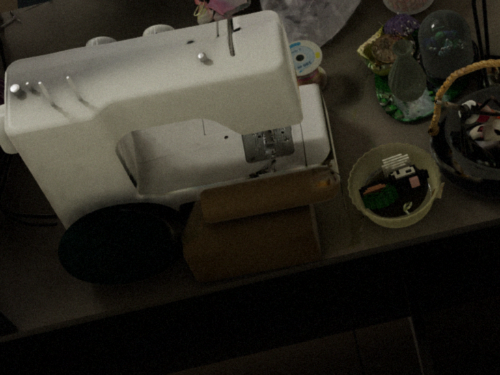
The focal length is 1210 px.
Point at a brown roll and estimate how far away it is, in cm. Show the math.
Position in the image: (291, 195)
Opposite edges: (200, 200), (341, 185)
Apparent size = sqrt((341 - 200)^2 + (200 - 185)^2) = 142 px
True size: about 18.7 cm
Depth = focal length * true size / apparent size = 1210 * 18.7 / 142 = 159.3 cm
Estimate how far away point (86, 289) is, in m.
1.696
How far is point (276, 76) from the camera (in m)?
1.492
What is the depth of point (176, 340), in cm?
189.4
